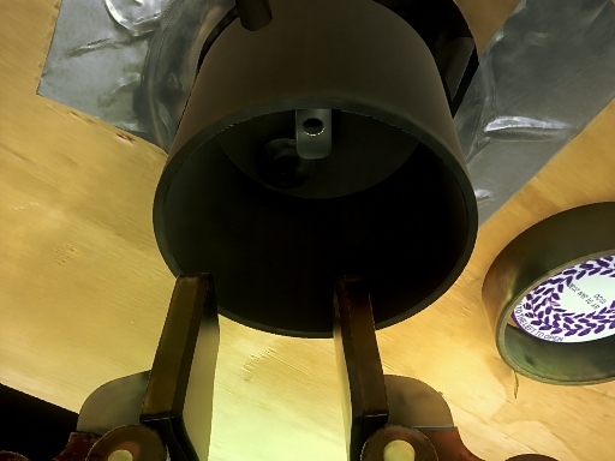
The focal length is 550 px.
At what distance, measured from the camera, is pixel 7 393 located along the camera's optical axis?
0.527m

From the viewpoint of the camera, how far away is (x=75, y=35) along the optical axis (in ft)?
0.561

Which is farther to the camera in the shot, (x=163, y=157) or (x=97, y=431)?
(x=163, y=157)

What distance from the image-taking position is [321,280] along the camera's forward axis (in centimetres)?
17.7

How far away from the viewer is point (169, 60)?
0.559ft

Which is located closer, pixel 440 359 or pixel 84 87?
pixel 84 87

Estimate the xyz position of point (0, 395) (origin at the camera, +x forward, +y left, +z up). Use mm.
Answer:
(521, 289, -156)

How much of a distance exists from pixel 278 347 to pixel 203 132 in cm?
17.5

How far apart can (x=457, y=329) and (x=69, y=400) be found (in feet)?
0.698

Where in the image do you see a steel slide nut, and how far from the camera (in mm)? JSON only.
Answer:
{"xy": [318, 144], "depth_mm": 182}

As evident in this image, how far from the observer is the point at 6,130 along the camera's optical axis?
7.63 inches

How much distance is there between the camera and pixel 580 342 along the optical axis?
0.841ft

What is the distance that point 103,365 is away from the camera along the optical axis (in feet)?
0.932

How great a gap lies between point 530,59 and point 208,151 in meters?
0.106

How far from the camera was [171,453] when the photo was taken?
0.098 metres

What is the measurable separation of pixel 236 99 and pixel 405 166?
0.092 m

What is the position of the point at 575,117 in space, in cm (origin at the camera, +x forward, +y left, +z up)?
(18.7, -9.1, 3.8)

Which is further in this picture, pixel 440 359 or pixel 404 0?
pixel 440 359
